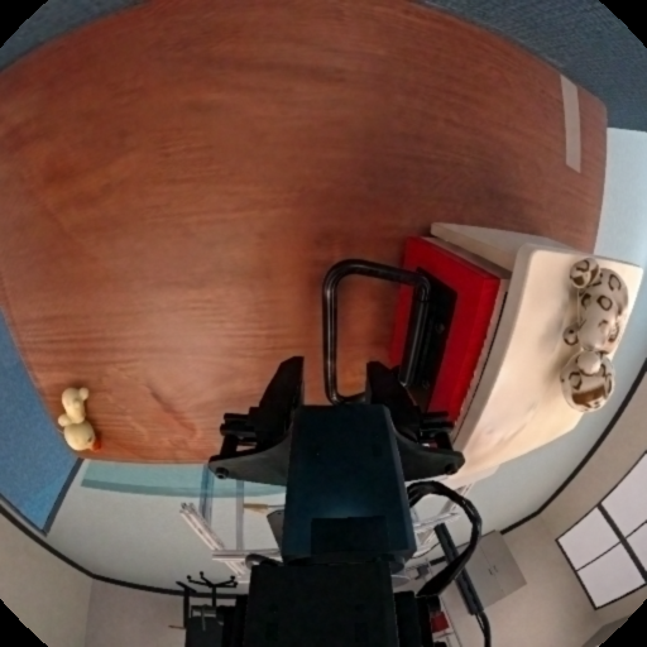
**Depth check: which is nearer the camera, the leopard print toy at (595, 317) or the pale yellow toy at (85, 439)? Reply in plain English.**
The leopard print toy, I think.

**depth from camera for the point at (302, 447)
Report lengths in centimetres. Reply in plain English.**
Roughly 7.1 cm.

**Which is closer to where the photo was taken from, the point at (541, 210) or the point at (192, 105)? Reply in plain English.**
The point at (192, 105), I think.

